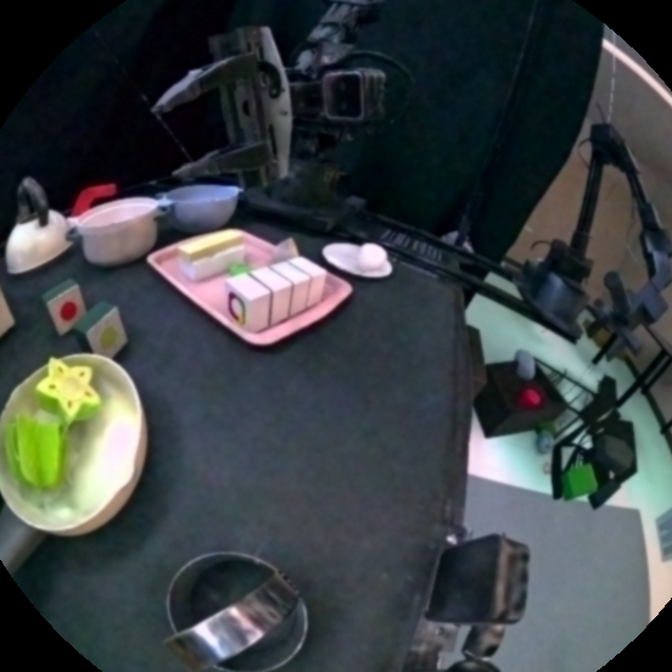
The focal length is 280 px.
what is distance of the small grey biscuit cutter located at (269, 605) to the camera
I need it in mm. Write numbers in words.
Fifty-three millimetres
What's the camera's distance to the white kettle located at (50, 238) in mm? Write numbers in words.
Two hundred twenty-four millimetres
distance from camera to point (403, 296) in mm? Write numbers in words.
Three hundred forty-eight millimetres
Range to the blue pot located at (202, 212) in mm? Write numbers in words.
Three hundred thirty-eight millimetres
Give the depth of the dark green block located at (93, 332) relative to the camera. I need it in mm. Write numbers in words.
One hundred forty-nine millimetres
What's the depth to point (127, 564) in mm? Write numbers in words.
Eighty-two millimetres
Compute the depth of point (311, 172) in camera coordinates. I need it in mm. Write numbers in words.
Four hundred two millimetres
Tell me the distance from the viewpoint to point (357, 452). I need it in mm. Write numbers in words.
One hundred seventy-two millimetres
